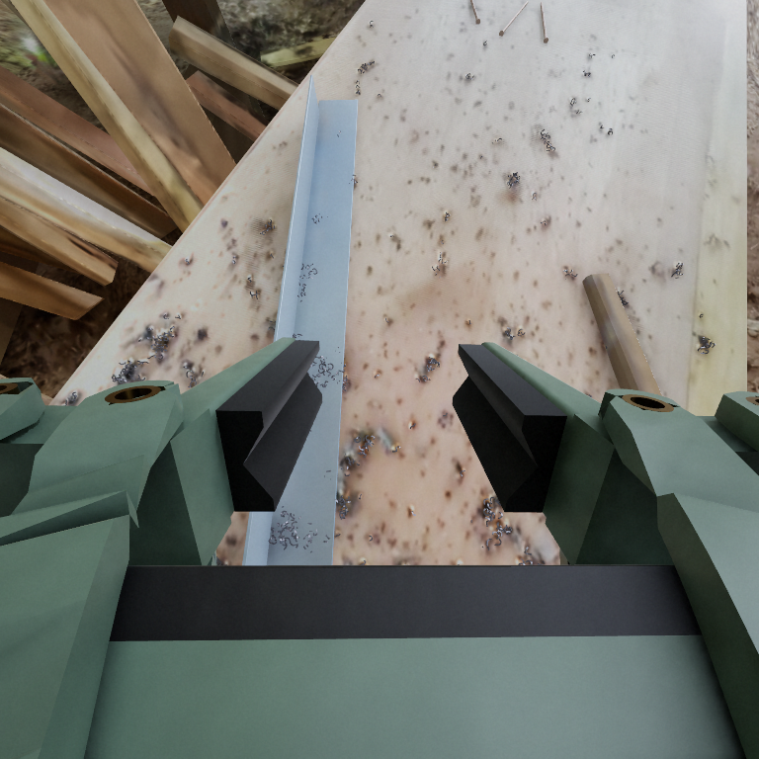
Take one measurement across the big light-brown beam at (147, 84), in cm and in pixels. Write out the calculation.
Physical size ~ 7.1 cm
Opposite edges: (123, 103), (174, 63)
Apparent size = sqrt((174 - 123)**2 + (103 - 63)**2) = 65 px
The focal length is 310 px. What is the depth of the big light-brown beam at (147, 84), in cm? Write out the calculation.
Distance from the camera = focal length * physical size / apparent size = 310 * 7.1 / 65 = 33.9 cm
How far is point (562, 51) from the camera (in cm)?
27.6
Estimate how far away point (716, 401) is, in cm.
17.0
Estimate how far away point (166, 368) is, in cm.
17.0
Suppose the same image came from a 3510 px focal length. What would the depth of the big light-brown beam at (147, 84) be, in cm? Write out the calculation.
Distance from the camera = focal length * physical size / apparent size = 3510 * 7.1 / 65 = 383.4 cm
